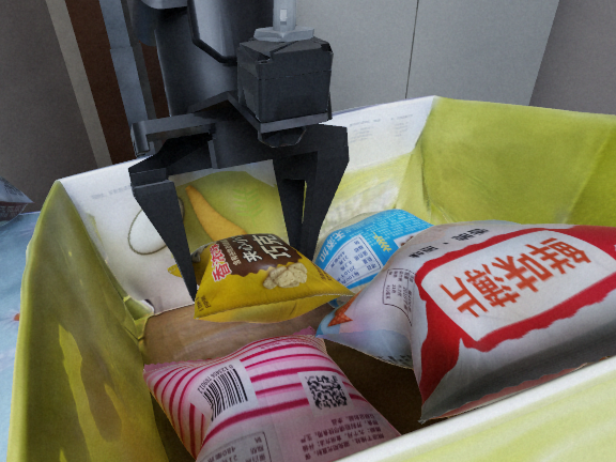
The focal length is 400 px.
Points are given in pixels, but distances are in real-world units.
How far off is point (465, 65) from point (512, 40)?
0.580 ft

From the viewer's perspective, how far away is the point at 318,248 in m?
0.296

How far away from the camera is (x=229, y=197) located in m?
0.312

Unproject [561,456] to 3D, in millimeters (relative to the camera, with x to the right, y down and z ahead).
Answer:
(71, 66, 127)

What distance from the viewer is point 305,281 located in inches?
8.69

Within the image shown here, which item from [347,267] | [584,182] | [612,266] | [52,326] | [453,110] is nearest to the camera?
[52,326]

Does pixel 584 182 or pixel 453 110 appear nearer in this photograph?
pixel 584 182

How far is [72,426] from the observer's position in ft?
0.329

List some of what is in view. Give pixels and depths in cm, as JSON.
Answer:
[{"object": "gold snack bag", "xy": [232, 268], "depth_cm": 22.0}]

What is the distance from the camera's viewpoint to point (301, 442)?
160 mm

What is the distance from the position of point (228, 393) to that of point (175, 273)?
13.0 cm

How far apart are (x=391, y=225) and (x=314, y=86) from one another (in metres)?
0.162

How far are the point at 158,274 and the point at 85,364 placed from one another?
0.157 m

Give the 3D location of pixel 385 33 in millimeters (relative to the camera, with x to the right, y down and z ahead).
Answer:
(273, -773, 1801)

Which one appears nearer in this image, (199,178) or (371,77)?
(199,178)

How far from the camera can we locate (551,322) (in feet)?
0.482

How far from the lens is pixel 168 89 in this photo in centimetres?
20.6

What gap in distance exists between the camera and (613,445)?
0.137 m
